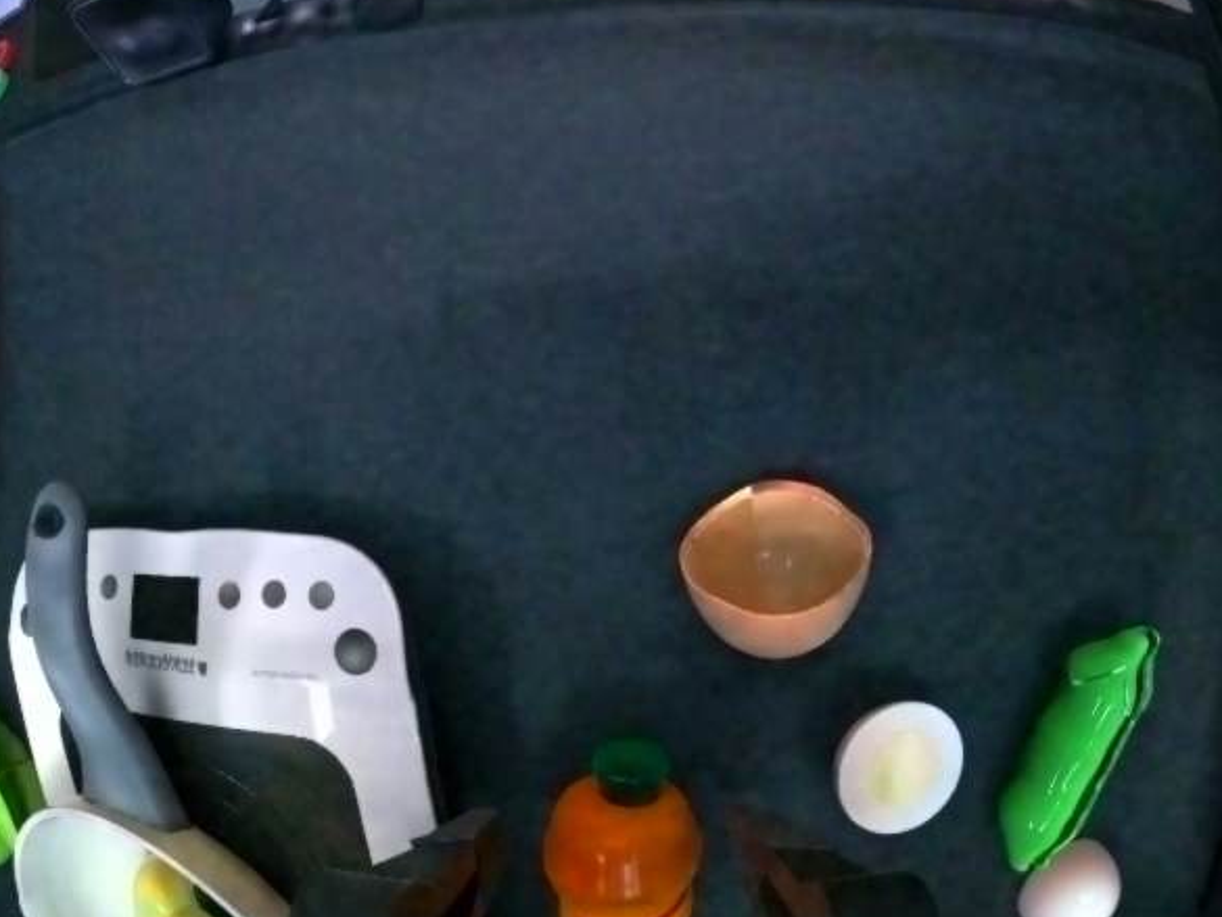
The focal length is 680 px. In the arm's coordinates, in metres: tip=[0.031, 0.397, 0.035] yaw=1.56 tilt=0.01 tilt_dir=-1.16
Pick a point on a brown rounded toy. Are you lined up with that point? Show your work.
Brown rounded toy: pixel (782, 602)
Where the gripper would land: (620, 798)
Error right in the picture ≈ 0.045 m
Error up in the picture ≈ 0.061 m
Picture right, in the arm's axes = (cos(yaw), sin(yaw)) = (cos(1.56), sin(1.56)) = (0.011, 1.000)
Picture up, in the arm's axes = (-sin(yaw), cos(yaw)) = (-1.000, 0.011)
Move = error right * picture right + error up * picture up = 0.045 * (0.011, 1.000) + 0.061 * (-1.000, 0.011) = (-0.061, 0.046) m
New position = tip + move = (0.031, 0.397) + (-0.061, 0.046) = (-0.030, 0.443) m
Distance to move = sqrt((-0.061)^2 + 0.046^2) = 0.076 m
Lined up (within 0.02 m)? 0.076 >= 0.02, so no
